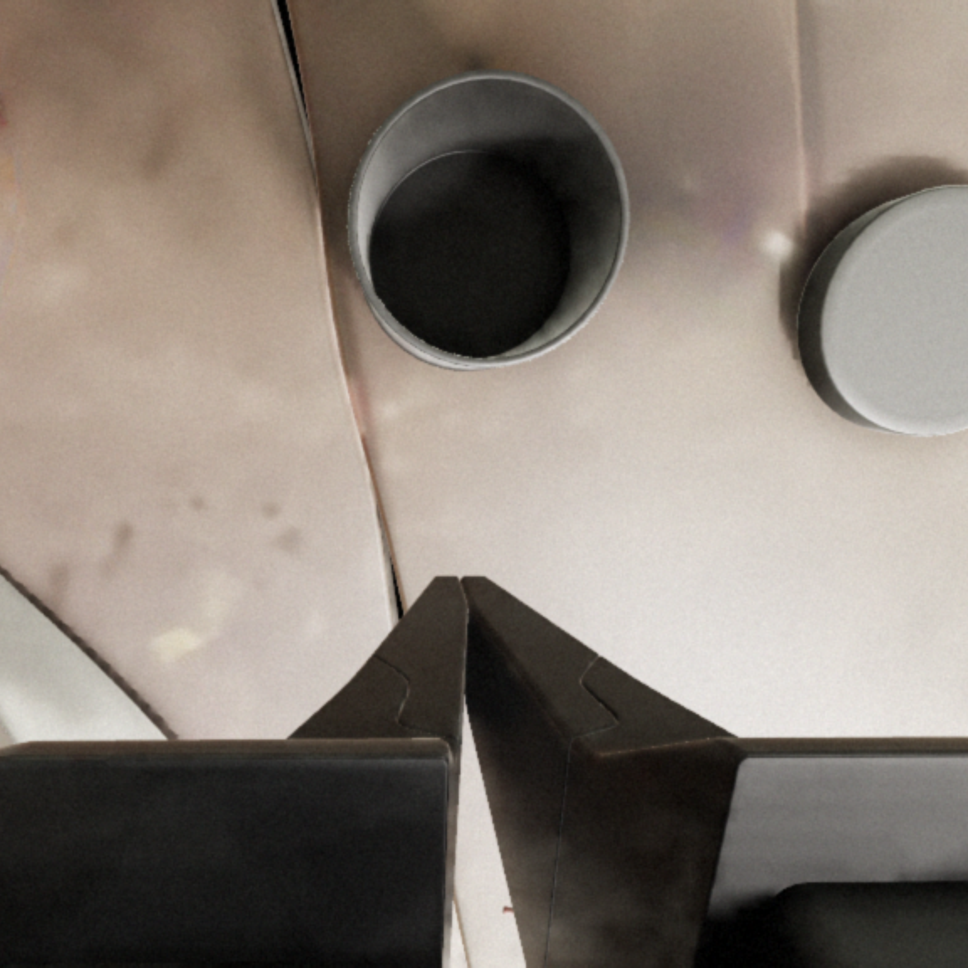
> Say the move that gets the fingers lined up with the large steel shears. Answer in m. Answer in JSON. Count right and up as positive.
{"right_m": -0.119, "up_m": -0.055}
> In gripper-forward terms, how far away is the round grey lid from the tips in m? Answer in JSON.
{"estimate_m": 0.075}
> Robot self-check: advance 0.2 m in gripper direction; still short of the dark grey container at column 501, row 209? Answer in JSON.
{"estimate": false}
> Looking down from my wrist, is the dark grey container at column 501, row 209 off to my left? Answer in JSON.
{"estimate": false}
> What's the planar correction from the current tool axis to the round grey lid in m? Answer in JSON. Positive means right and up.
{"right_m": 0.131, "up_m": 0.048}
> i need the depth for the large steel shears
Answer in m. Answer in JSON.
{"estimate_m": 0.190}
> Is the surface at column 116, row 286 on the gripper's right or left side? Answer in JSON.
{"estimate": "left"}
